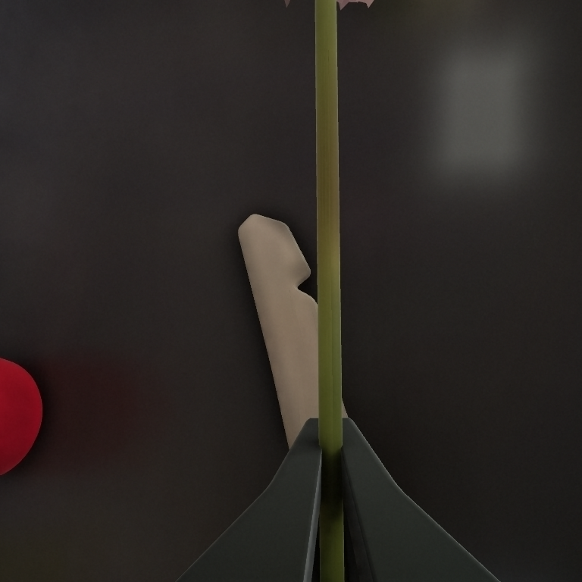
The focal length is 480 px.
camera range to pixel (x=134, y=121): 25.3 centimeters.
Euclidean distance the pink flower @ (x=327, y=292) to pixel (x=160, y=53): 22.7 centimeters.
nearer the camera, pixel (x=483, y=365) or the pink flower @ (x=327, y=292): The pink flower @ (x=327, y=292).
